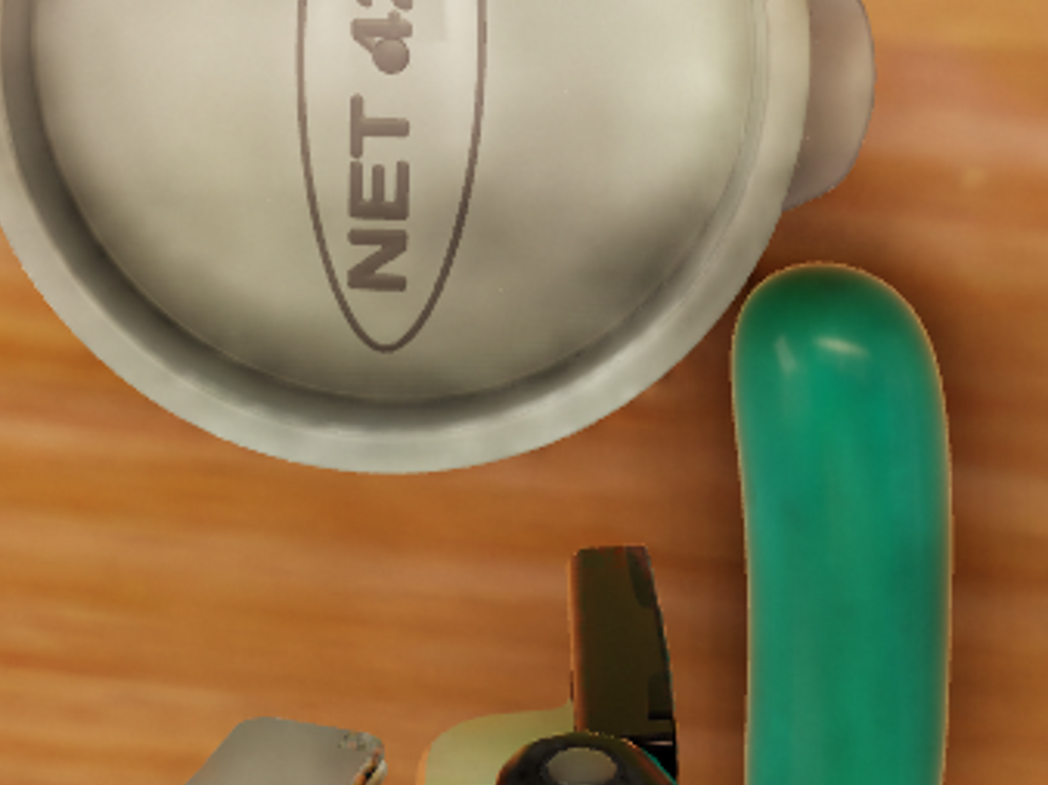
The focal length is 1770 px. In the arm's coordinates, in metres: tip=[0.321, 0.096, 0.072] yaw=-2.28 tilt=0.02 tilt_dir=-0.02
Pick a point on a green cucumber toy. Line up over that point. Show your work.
Green cucumber toy: pixel (838, 674)
Spot straight below the gripper: (875, 561)
Offset right in the picture ≈ -0.004 m
Offset up in the picture ≈ -0.012 m
Picture right, in the arm's axes = (cos(yaw), sin(yaw)) = (cos(-2.28), sin(-2.28)) = (-0.651, -0.759)
Picture up, in the arm's axes = (-sin(yaw), cos(yaw)) = (0.759, -0.651)
Move = offset right × picture right + offset up × picture up = -0.004 × (-0.651, -0.759) + (-0.012) × (0.759, -0.651) = (-0.007, 0.011) m
Goal = tip + move = (0.321, 0.096) + (-0.007, 0.011) = (0.314, 0.107) m
Distance to move = √((-0.007)² + 0.011²) = 0.013 m
Lined up already (within 0.02 m)? 0.013 < 0.02, so yes
